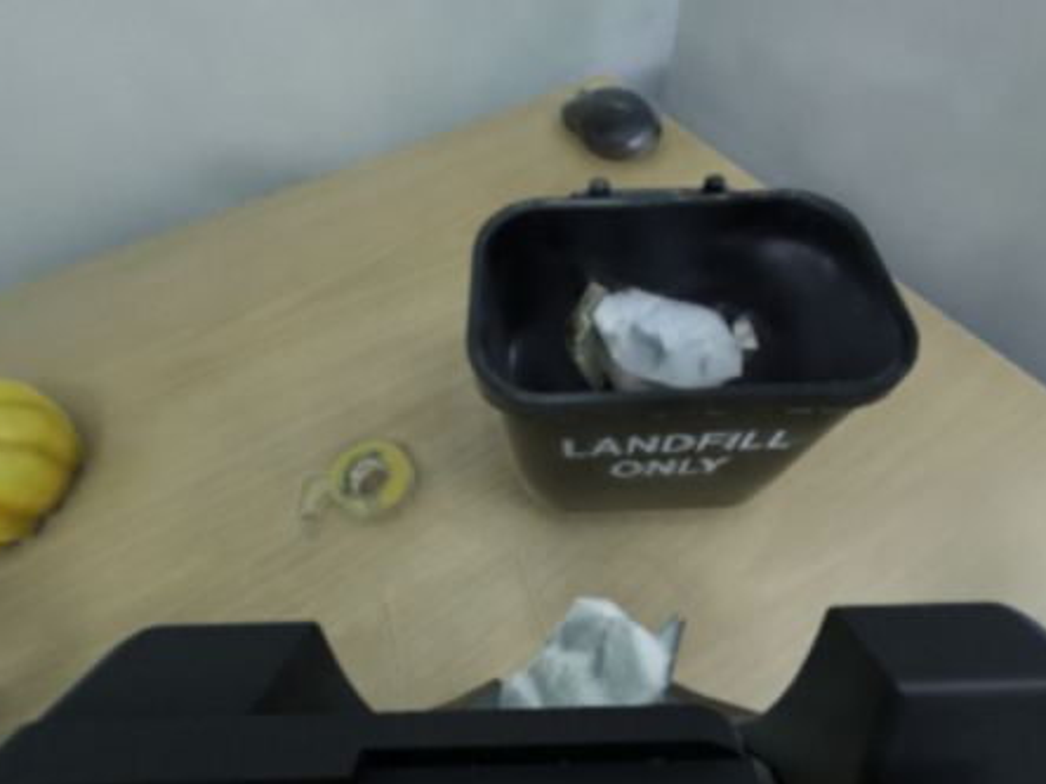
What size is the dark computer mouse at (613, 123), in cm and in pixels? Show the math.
Real span ≈ 11.0 cm
Edges: (563, 123), (663, 123)
Span in pixels = 663 - 563 = 100 px
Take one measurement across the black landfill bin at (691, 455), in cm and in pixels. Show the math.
Real span ≈ 19.0 cm
Edges: (466, 350), (918, 333)
Span in pixels = √((918 - 466)² + (350 - 333)²) = 452 px
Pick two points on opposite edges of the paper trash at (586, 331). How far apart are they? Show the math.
Real span ≈ 5.6 cm
Edges: (584, 296), (591, 388)
Span in pixels = √((591 - 584)² + (388 - 296)²) = 92 px
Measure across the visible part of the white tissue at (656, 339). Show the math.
Real span ≈ 8.6 cm
Edges: (591, 342), (732, 336)
Span in pixels = √((732 - 591)² + (342 - 336)²) = 141 px
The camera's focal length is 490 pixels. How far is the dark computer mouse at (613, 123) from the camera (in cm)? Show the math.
Distance = focal length × real span / span in pixels = 490 × 11.0 / 100 = 53.9 cm
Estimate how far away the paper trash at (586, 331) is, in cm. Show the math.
Distance = focal length × real span / span in pixels = 490 × 5.6 / 92 = 29.8 cm
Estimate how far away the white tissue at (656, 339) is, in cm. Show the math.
Distance = focal length × real span / span in pixels = 490 × 8.6 / 141 = 29.9 cm
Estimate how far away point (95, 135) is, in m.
0.477
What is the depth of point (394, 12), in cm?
53.9
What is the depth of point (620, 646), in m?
0.129
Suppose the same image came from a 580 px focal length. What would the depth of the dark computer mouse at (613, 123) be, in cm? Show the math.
Distance = focal length × real span / span in pixels = 580 × 11.0 / 100 = 63.8 cm
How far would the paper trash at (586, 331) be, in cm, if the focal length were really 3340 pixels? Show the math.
Distance = focal length × real span / span in pixels = 3340 × 5.6 / 92 = 203.3 cm
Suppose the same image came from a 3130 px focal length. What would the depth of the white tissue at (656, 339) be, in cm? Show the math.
Distance = focal length × real span / span in pixels = 3130 × 8.6 / 141 = 190.9 cm
